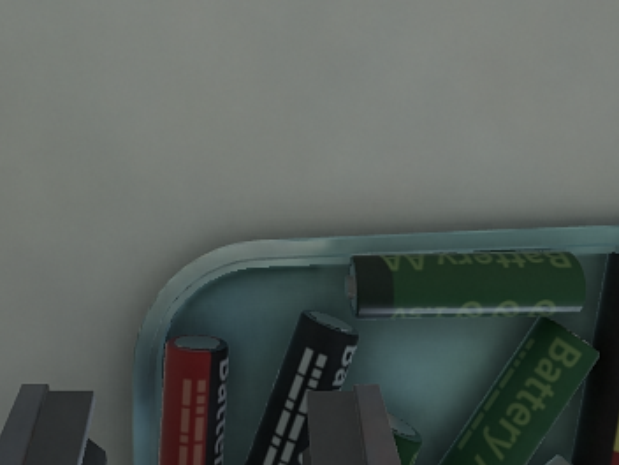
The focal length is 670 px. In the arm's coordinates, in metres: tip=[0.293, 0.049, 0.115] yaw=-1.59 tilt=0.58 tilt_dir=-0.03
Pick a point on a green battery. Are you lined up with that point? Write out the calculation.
Green battery: pixel (498, 421)
Spot straight below the gripper: (211, 369)
Offset right in the image ≈ 0.062 m
Offset up in the image ≈ -0.012 m
Image right, in the arm's axes = (cos(yaw), sin(yaw)) = (cos(-1.59), sin(-1.59)) = (-0.019, -1.000)
Image up, in the arm's axes = (-sin(yaw), cos(yaw)) = (1.000, -0.019)
Move = offset right · image right + offset up · image up = 0.062 · (-0.019, -1.000) + (-0.012) · (1.000, -0.019) = (-0.013, -0.062) m
New position = tip + move = (0.293, 0.049) + (-0.013, -0.062) = (0.280, -0.013) m
Distance to move = √((-0.013)² + (-0.062)²) = 0.063 m
Lined up (within 0.02 m)? 0.063 ≥ 0.02, so no
